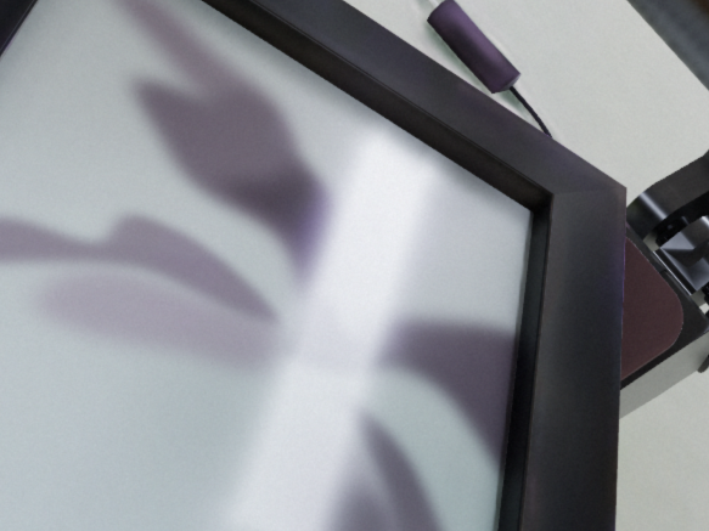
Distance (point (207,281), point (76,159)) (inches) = 1
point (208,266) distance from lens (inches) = 7
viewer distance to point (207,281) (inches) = 7
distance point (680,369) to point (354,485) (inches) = 5
